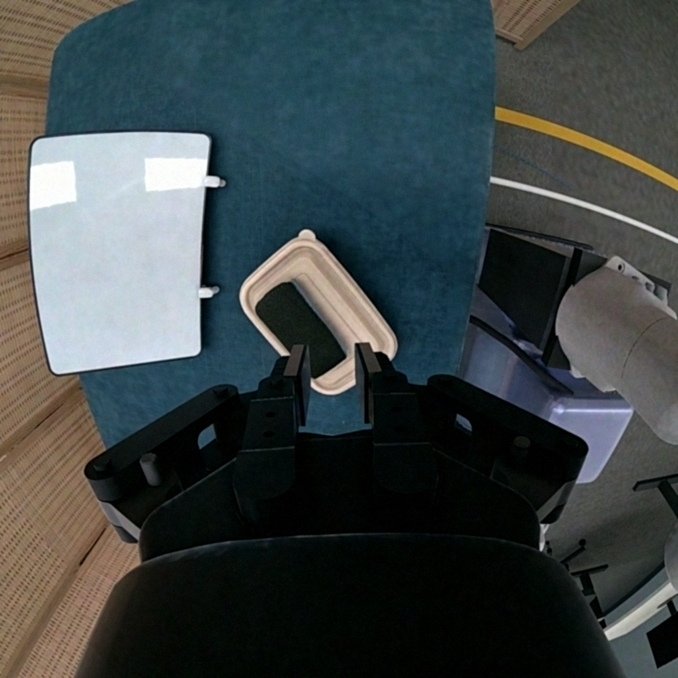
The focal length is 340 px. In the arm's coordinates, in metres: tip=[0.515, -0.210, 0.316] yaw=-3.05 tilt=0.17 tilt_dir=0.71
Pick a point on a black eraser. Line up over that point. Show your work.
Black eraser: pixel (276, 313)
Going straight down, the gripper lands at: (359, 257)
Error right in the image ~ -0.086 m
Error up in the image ~ -0.044 m
Image right, in the arm's axes = (cos(yaw), sin(yaw)) = (cos(-3.05), sin(-3.05)) = (-0.996, -0.091)
Image up, in the arm's axes = (-sin(yaw), cos(yaw)) = (0.091, -0.996)
Move = error right * image right + error up * image up = -0.086 * (-0.996, -0.091) + (-0.044) * (0.091, -0.996) = (0.082, 0.052) m
Target = tip + move = (0.515, -0.210) + (0.082, 0.052) = (0.597, -0.158) m
Length of the move = sqrt(0.082**2 + 0.052**2) = 0.097 m
Already lined up (within 0.02 m)? 0.097 >= 0.02, so no
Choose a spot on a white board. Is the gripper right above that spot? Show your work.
White board: pixel (144, 230)
Going straight down, the gripper lands at: (359, 257)
Error right in the image ~ -0.247 m
Error up in the image ~ 0.062 m
Image right, in the arm's axes = (cos(yaw), sin(yaw)) = (cos(-3.05), sin(-3.05)) = (-0.996, -0.091)
Image up, in the arm's axes = (-sin(yaw), cos(yaw)) = (0.091, -0.996)
Move = error right * image right + error up * image up = -0.247 * (-0.996, -0.091) + 0.062 * (0.091, -0.996) = (0.252, -0.039) m
Target = tip + move = (0.515, -0.210) + (0.252, -0.039) = (0.767, -0.249) m
Length of the move = sqrt(0.252**2 + (-0.039)**2) = 0.255 m
Lined up (within 0.02 m)? 0.255 >= 0.02, so no
